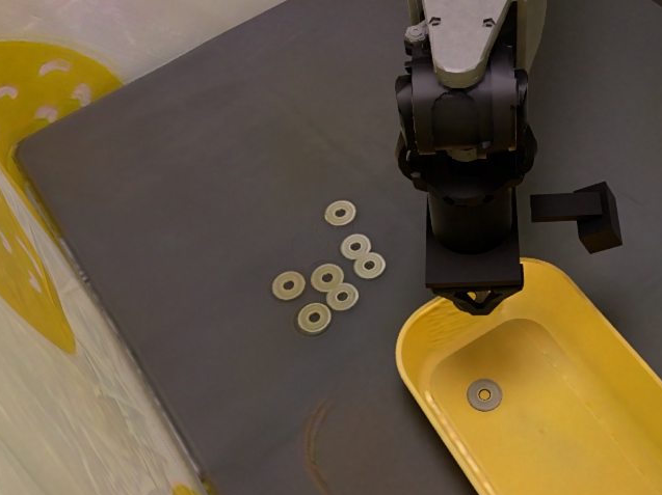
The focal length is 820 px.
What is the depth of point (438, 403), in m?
0.705
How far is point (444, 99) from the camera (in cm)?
46.4
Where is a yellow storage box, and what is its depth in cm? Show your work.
Pixel: (623, 457)
Endpoints: (463, 471), (637, 353)
Span in the image = √((637 − 463)² + (471 − 353)²) = 210 px
True span ≈ 16.9 cm
Distance = focal length × true span / span in the image = 820 × 16.9 / 210 = 66.0 cm
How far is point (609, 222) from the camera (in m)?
0.560
